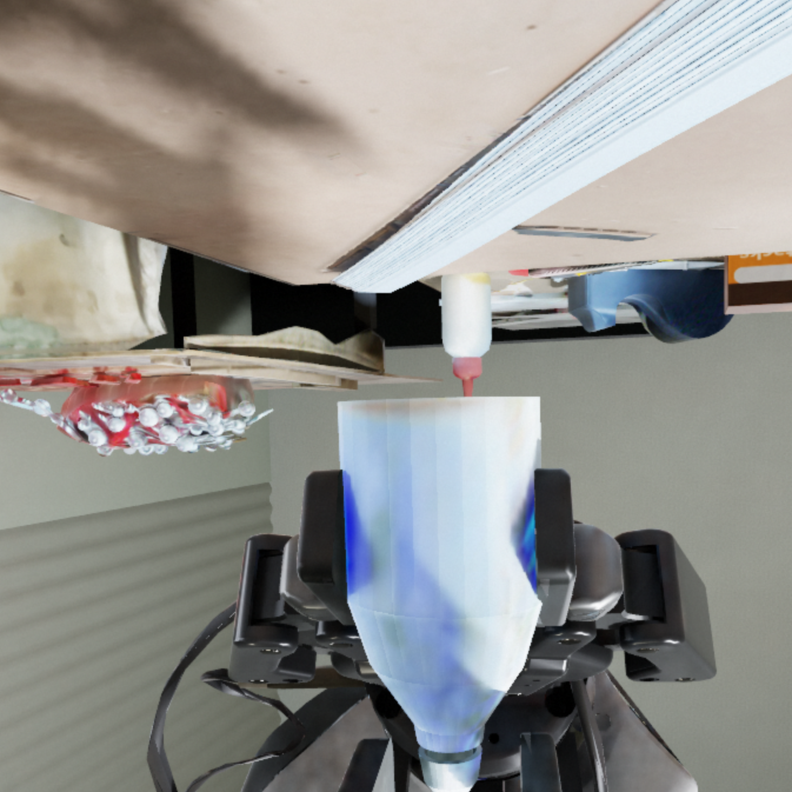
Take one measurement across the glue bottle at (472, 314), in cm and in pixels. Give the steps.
Actual size ≈ 5.0 cm
Opposite edges: (442, 315), (490, 314)
Size in pixels = sqrt((490 - 442)^2 + (315 - 314)^2) = 48 px
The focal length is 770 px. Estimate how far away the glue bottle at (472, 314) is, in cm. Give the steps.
Depth = focal length * actual size / size in pixels = 770 * 5.0 / 48 = 80.2 cm
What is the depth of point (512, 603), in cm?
13.6
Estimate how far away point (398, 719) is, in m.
0.243
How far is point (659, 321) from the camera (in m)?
0.820
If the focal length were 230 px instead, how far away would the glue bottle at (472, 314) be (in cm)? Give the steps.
Depth = focal length * actual size / size in pixels = 230 * 5.0 / 48 = 24.0 cm
